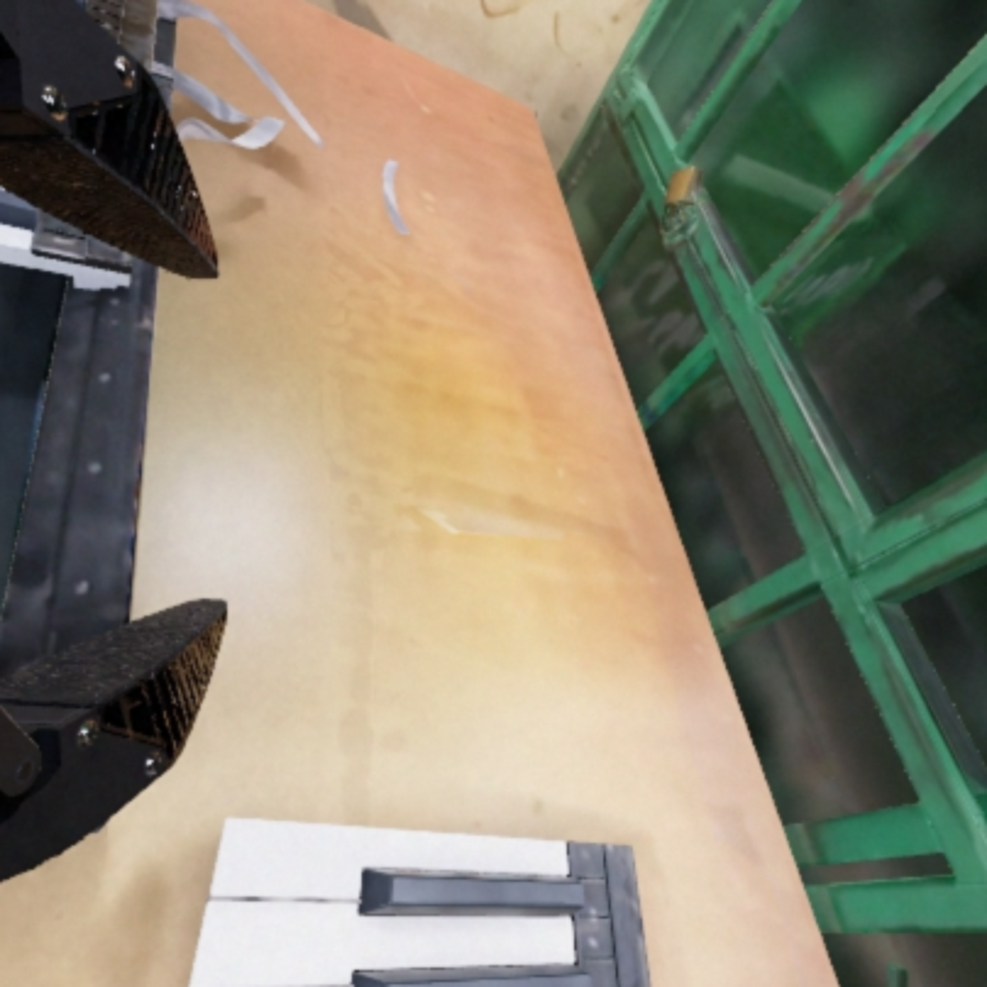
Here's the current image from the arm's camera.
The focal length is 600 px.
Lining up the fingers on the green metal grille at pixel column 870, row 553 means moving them 31.8 cm to the right and 6.6 cm down.
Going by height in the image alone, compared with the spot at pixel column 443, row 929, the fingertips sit higher.
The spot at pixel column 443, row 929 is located 18.7 cm from the end effector's fingertips.
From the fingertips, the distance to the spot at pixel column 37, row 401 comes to 14.5 cm.
